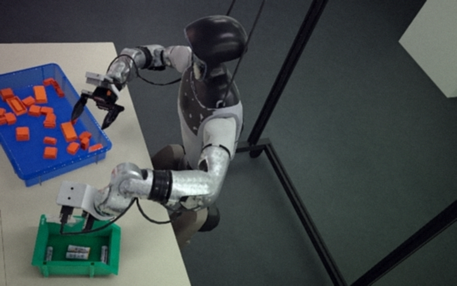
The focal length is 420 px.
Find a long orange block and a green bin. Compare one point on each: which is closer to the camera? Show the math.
Long orange block: pixel (67, 126), depth: about 122.6 cm
Green bin: pixel (111, 241), depth: about 101.5 cm
Comparison: 101.5 < 122.6
Closer: green bin
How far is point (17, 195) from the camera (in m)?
1.07
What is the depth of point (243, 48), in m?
0.93
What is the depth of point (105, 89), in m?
1.08
